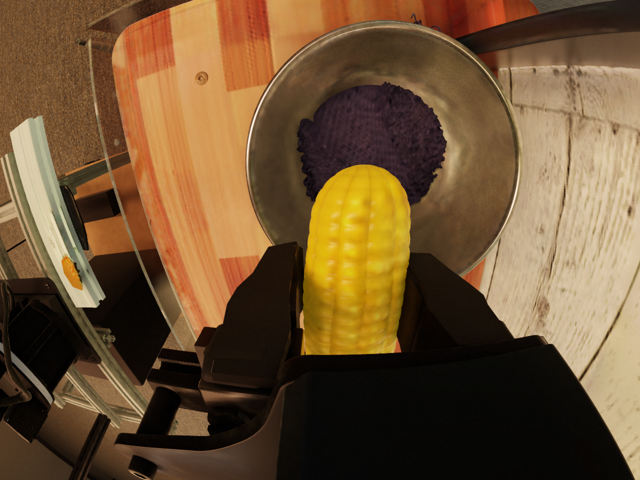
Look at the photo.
**How far are the pincers' tips from the silver metal container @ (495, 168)?**
roughly 9.1 cm

